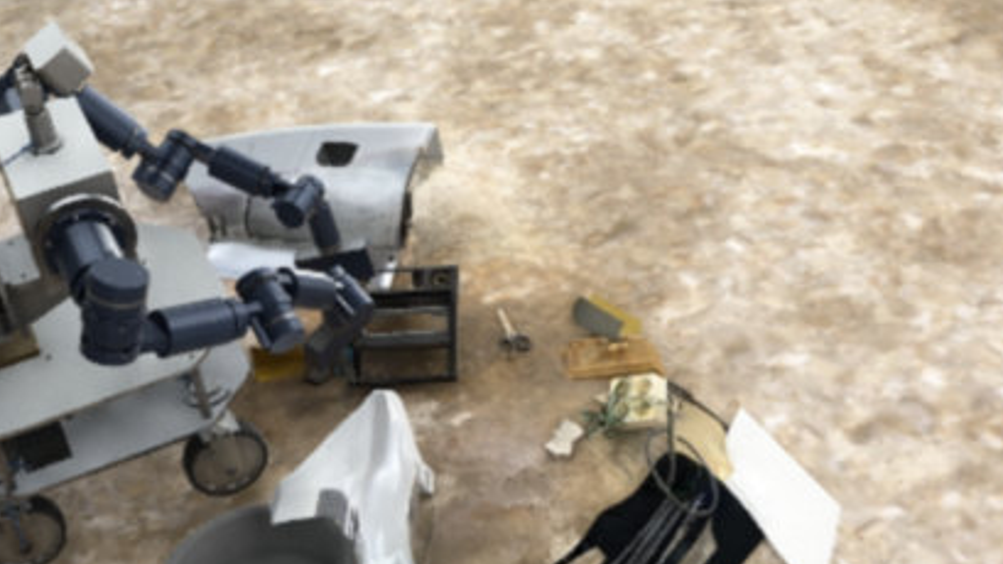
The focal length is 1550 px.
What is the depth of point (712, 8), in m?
4.445
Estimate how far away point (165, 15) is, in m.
4.744
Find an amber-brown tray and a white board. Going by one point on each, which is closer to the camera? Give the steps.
Amber-brown tray: pixel (621, 361), depth ≈ 323.6 cm
White board: pixel (778, 513), depth ≈ 286.7 cm
Compare the depths: 286.7 < 323.6
Answer: white board
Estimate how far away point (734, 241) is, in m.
3.559
